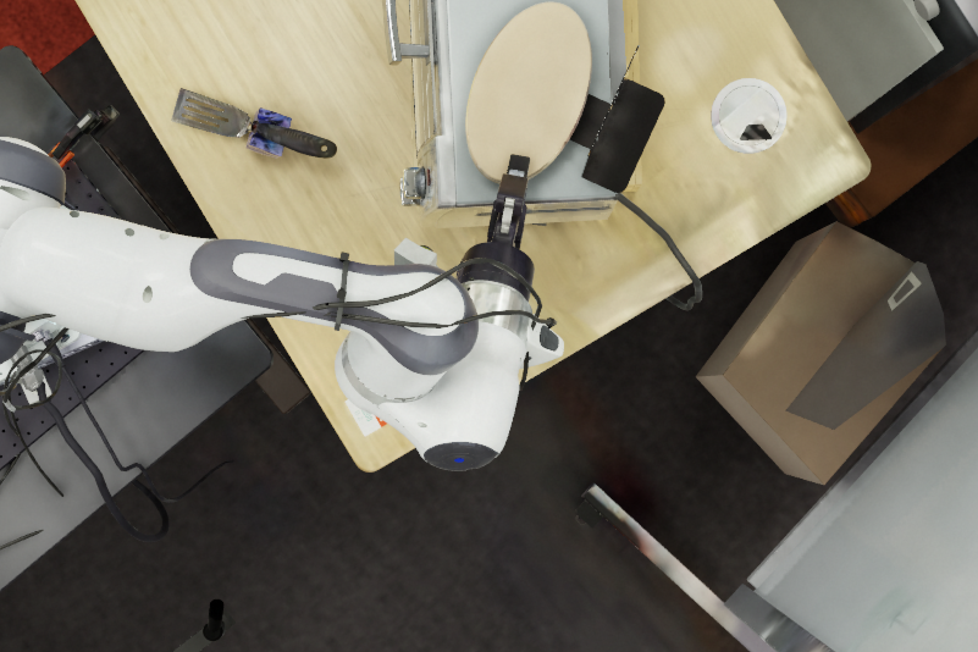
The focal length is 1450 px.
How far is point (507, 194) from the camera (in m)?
1.46
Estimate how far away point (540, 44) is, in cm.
156.5
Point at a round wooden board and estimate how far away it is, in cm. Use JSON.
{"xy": [517, 117], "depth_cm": 155.9}
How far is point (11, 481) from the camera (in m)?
2.05
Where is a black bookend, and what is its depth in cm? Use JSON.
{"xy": [607, 166], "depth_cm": 157.3}
